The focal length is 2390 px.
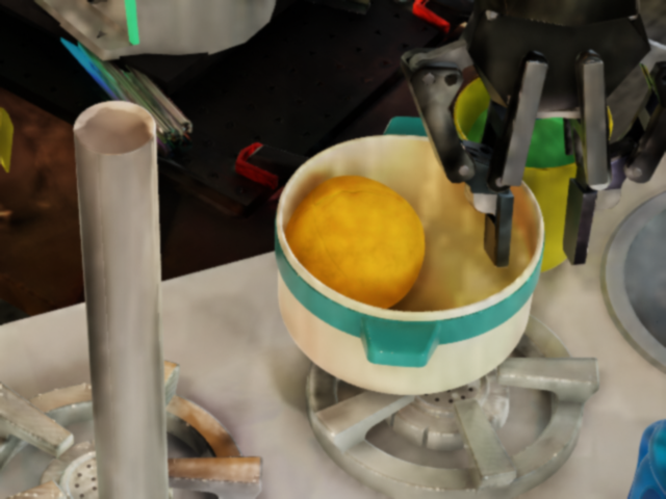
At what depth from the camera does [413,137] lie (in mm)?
1139

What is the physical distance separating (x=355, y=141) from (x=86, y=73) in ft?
2.250

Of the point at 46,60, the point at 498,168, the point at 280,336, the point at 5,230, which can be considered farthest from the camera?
the point at 46,60

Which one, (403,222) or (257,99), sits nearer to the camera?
(403,222)

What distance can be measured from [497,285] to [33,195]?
0.635m

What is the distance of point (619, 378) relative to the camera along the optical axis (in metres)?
1.146

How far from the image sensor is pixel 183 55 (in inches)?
69.25

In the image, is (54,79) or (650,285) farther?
(54,79)

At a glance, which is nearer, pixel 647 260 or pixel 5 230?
pixel 647 260

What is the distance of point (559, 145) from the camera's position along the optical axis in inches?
45.20

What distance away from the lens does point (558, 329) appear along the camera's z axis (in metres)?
1.169

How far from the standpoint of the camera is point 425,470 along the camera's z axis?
1085mm

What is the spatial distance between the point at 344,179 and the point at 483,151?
67 mm

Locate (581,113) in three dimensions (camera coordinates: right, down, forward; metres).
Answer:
(0.111, -0.061, 1.071)

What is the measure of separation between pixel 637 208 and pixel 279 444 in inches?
9.71

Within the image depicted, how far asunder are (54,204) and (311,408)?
0.631 meters

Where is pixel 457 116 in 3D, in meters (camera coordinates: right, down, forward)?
(0.060, -0.064, 1.157)

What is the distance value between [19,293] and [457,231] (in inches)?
21.96

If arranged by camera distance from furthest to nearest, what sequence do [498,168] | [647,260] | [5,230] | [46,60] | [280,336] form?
[46,60] → [5,230] → [647,260] → [280,336] → [498,168]

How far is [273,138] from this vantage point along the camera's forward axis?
1.742m

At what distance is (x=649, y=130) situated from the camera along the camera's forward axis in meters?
1.081

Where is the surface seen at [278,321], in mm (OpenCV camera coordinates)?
(-27, 35, 1166)

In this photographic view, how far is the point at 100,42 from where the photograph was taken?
1757 mm
